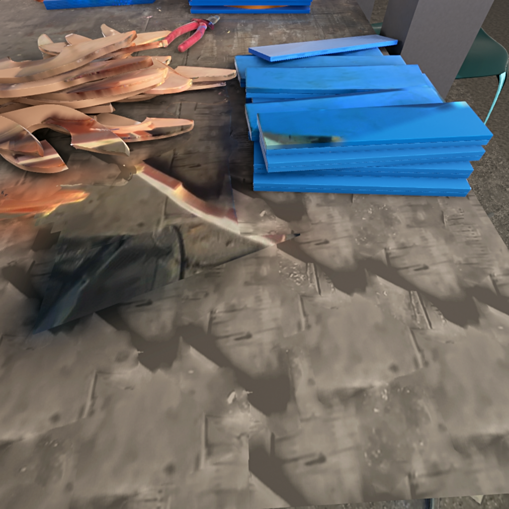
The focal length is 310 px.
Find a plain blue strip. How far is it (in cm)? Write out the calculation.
Position in the image: (259, 76)
Edges: (245, 81), (424, 78)
Apparent size = √((424 - 245)² + (81 - 78)²) = 179 px
True size ≈ 28.6 cm
Depth = focal length × true size / apparent size = 310 × 28.6 / 179 = 49.5 cm
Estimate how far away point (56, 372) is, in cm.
30.3
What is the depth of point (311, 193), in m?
0.43
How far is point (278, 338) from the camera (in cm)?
31.8
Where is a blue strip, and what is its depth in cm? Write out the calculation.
Position in the image: (242, 7)
Edges: (191, 6), (310, 8)
Apparent size = √((310 - 191)² + (8 - 6)²) = 119 px
True size ≈ 29.3 cm
Depth = focal length × true size / apparent size = 310 × 29.3 / 119 = 76.3 cm
